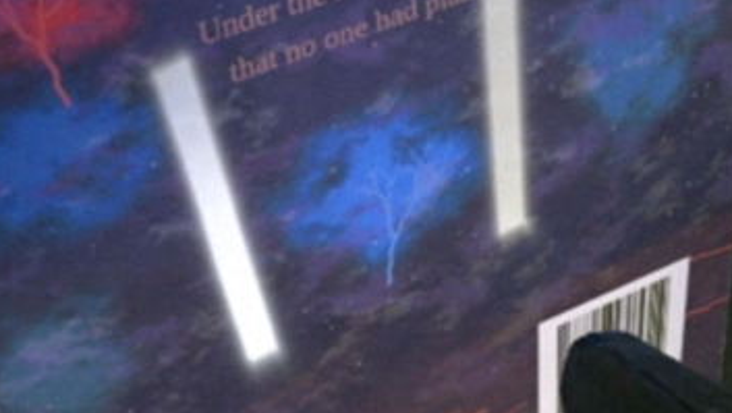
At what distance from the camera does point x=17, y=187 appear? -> 7.1 inches.
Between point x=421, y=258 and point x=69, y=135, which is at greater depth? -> Point x=421, y=258.
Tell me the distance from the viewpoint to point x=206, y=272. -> 8.1 inches.
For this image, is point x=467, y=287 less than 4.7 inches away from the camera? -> No.
